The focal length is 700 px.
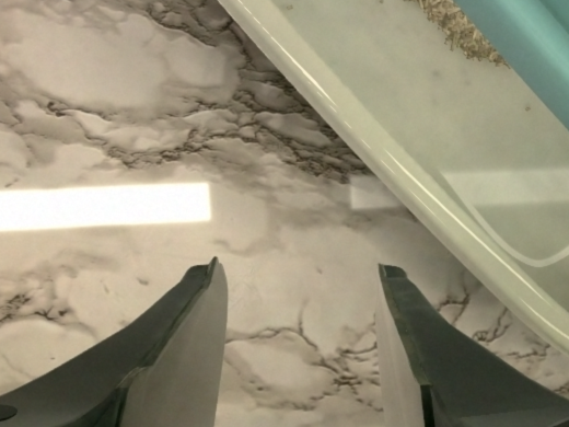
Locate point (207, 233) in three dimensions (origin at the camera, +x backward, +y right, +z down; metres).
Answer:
(-0.362, -0.040, 0.010)

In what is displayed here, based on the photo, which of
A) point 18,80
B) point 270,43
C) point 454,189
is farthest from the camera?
point 454,189

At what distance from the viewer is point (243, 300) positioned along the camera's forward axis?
363 mm

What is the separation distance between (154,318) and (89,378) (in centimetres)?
2.5

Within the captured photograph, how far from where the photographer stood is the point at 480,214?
1.251 feet

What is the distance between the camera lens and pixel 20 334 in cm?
34.5

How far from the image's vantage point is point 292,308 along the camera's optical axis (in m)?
0.37

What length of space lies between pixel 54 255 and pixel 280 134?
13.0cm

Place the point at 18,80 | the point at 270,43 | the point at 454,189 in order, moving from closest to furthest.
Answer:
1. the point at 270,43
2. the point at 18,80
3. the point at 454,189

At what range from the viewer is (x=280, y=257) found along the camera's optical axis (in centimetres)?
36.7

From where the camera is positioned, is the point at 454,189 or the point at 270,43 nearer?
the point at 270,43

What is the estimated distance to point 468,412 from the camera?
0.242ft

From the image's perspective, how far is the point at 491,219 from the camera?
38.2 centimetres

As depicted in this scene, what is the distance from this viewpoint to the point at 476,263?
11.17 inches

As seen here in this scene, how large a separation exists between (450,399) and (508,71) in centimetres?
34.3

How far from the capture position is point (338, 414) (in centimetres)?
36.7

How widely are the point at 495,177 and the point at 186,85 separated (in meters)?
0.17

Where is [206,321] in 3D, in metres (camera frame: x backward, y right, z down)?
(-0.132, -0.015, 0.020)

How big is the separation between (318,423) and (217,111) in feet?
0.56

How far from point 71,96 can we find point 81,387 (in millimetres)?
291

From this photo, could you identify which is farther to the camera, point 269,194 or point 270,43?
point 269,194

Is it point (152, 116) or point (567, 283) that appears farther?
point (567, 283)

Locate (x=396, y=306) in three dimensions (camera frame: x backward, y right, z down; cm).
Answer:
(-11.8, 1.9, 1.6)
